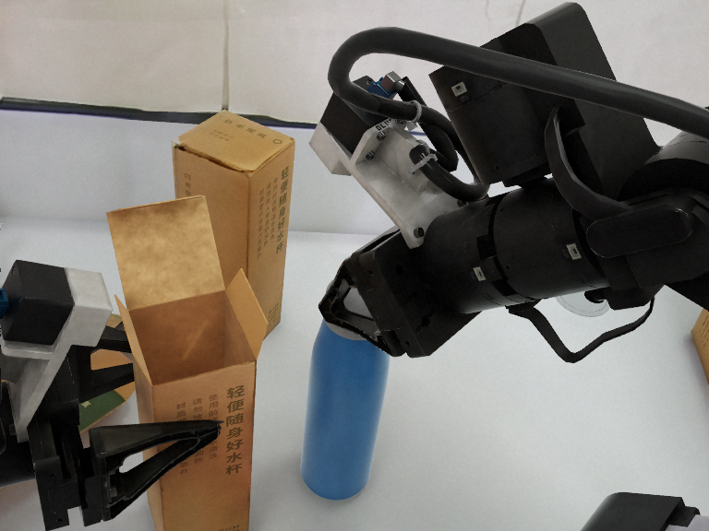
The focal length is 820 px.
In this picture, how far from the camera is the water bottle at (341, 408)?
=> 22.0 inches
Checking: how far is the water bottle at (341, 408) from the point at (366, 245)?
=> 6.1 inches
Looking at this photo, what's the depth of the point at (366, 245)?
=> 17.7 inches
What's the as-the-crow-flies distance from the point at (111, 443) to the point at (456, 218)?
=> 8.5 inches
